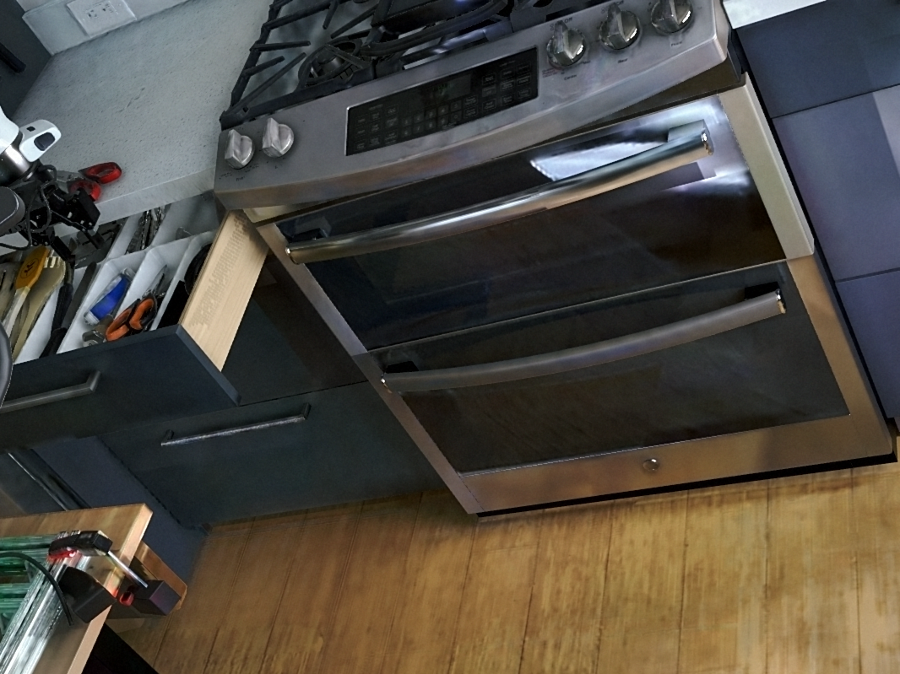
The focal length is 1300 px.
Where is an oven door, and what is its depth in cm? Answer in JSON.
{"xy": [724, 392], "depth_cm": 204.5}
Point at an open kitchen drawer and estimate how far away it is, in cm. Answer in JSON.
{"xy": [75, 389], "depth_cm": 188.3}
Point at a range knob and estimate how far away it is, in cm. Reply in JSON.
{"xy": [245, 153], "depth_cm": 190.2}
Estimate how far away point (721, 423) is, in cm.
210.0
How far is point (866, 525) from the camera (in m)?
2.054
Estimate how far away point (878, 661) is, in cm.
189.1
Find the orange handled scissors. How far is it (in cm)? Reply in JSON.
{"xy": [138, 310], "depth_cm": 200.5}
